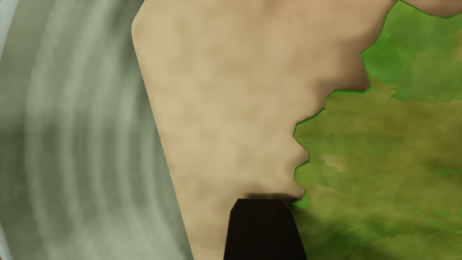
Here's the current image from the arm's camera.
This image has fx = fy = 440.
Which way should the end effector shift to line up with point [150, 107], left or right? left
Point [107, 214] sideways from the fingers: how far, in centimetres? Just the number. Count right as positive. -4.0
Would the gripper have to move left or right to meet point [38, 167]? left
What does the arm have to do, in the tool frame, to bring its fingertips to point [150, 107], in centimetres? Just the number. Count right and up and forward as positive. [-2.7, 2.3, 2.2]
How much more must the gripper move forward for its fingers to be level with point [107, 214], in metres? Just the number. 0.017
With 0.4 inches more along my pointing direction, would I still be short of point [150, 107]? yes
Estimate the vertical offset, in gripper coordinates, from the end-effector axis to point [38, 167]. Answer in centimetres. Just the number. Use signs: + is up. 1.5
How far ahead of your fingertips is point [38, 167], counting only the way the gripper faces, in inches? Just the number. 0.3
